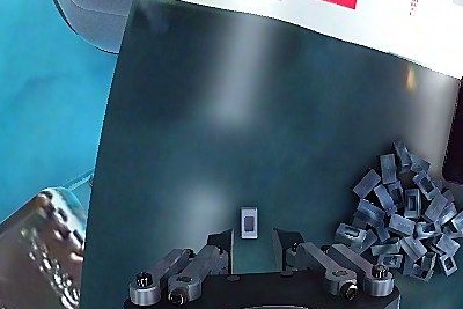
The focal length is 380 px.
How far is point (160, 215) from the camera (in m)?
0.252
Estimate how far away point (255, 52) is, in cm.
24.7
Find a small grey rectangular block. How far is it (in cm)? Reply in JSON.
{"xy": [248, 223], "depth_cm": 25.0}
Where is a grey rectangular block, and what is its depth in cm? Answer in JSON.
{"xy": [372, 179], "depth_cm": 24.4}
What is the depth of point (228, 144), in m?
0.250
